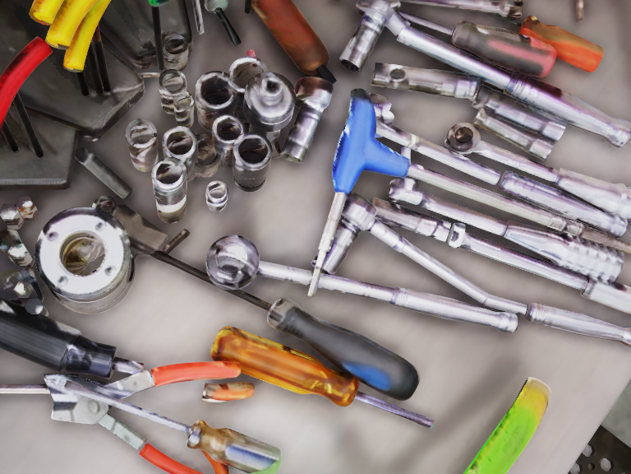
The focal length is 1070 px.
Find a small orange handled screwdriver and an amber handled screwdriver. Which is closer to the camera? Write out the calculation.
Small orange handled screwdriver: at (572, 48), depth ≈ 90.3 cm
Amber handled screwdriver: at (334, 388), depth ≈ 80.2 cm
Comparison: 80.2 < 90.3
Closer: amber handled screwdriver
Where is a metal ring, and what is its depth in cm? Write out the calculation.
Location: (92, 242)
Opposite edges: (55, 214), (118, 303)
Apparent size = √((118 − 55)² + (303 − 214)²) = 109 px
Real size ≈ 8.4 cm
Distance from the camera = focal length × real size / apparent size = 1070 × 8.4 / 109 = 82.5 cm
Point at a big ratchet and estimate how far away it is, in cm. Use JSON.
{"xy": [374, 15], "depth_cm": 88.4}
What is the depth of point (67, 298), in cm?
78.0
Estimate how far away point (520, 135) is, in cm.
88.1
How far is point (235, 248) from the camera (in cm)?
81.4
